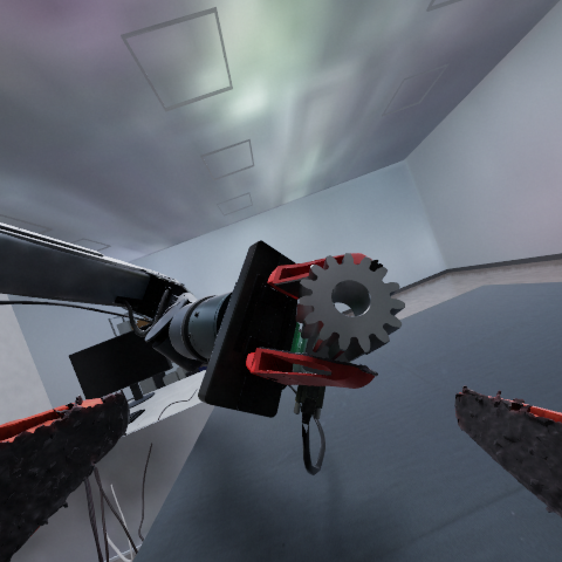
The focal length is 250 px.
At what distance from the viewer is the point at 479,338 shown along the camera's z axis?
0.447 meters

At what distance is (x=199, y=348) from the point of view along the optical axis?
0.194m

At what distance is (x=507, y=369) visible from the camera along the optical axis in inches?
13.13

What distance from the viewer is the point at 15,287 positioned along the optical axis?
32.3 cm

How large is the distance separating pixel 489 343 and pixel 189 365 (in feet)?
1.605

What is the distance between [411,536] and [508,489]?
0.089 m

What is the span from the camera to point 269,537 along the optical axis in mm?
233

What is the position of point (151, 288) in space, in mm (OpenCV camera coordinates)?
(-245, 19, 479)

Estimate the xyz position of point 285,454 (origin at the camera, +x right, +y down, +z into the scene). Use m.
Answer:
(0.006, 0.253, 0.345)

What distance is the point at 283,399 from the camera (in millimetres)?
523

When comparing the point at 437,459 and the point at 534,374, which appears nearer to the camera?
the point at 437,459

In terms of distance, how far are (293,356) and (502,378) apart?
0.370 m

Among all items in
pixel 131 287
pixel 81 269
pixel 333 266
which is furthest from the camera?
pixel 131 287

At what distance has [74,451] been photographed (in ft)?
0.166

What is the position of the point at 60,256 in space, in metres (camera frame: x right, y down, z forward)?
(-0.304, -0.030, 0.354)

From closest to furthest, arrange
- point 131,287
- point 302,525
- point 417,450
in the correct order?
point 302,525 < point 417,450 < point 131,287

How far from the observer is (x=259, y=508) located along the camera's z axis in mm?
272

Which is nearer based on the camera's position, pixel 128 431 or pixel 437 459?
pixel 437 459

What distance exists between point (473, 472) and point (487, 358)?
22.6 centimetres

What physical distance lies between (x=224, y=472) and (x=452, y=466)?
0.304 metres

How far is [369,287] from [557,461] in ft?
0.219

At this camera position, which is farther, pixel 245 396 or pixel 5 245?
pixel 5 245

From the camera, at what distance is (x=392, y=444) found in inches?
11.24
